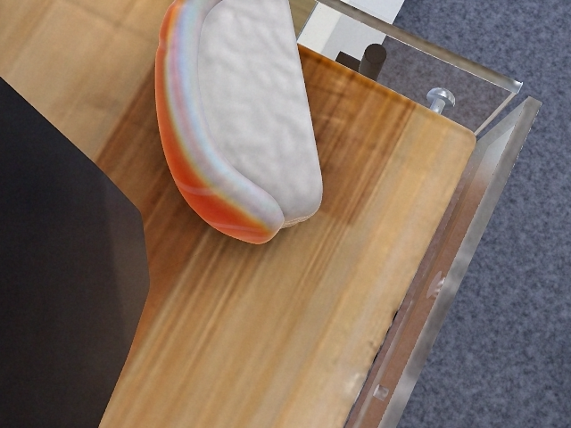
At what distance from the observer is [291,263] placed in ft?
0.48

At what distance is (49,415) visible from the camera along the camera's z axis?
5.2cm

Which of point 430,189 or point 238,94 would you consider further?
point 430,189

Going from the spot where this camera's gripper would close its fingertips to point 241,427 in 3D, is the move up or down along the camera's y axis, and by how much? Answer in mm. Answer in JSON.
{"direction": "down", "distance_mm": 42}

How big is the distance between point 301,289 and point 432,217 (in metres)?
0.04

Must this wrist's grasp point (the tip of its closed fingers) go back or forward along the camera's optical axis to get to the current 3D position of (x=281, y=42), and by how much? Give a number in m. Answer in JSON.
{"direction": "forward", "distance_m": 0.048}

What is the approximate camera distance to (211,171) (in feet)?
0.39

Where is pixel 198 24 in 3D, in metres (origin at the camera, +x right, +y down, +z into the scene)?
(-0.017, -0.038, 0.125)

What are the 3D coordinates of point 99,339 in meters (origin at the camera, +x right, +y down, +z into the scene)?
(-0.019, 0.013, 0.063)

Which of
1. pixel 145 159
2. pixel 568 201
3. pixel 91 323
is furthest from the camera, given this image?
pixel 568 201

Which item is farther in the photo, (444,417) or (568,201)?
(568,201)

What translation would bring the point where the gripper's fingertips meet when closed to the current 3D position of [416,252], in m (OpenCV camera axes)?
(0.018, 0.005, 0.064)

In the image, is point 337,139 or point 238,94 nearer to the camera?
point 238,94

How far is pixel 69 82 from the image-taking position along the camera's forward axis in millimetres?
152

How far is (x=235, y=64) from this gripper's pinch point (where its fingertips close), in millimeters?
60

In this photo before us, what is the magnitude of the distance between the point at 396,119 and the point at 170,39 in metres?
0.06

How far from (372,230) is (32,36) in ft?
0.31

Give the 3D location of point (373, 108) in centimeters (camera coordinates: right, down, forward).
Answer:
(2.1, -2.6, 15.3)

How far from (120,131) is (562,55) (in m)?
0.80

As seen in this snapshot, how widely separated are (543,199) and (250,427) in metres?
0.72

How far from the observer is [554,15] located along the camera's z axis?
0.83m

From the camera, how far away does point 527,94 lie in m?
0.80

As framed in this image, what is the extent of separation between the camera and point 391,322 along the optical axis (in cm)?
14.3

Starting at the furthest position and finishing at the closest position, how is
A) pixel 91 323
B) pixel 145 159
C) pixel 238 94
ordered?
pixel 145 159, pixel 238 94, pixel 91 323

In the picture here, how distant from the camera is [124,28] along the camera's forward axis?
0.15 meters

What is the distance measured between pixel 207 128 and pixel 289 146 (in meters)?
0.02

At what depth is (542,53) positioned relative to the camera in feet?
2.67
